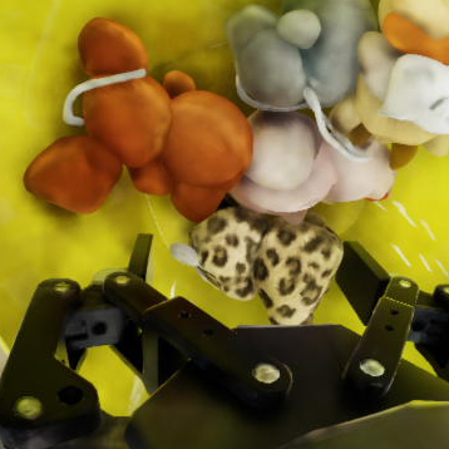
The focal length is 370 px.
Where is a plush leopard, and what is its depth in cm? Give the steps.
Position in the image: (279, 270)
Edge pixels: (232, 298), (282, 217)
Span in the image = √((282 − 232)² + (298 − 217)²) = 95 px
Physical span ≈ 3.9 cm
Depth = focal length × physical span ÷ span in the image = 370 × 3.9 ÷ 95 = 15.2 cm
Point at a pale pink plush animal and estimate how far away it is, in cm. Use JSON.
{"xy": [325, 164], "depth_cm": 12.9}
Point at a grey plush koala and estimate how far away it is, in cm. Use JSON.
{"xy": [314, 24], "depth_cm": 9.8}
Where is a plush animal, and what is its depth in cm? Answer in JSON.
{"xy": [406, 78], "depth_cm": 8.5}
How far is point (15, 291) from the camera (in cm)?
11.6
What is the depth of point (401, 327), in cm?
8.6
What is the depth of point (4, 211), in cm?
11.5
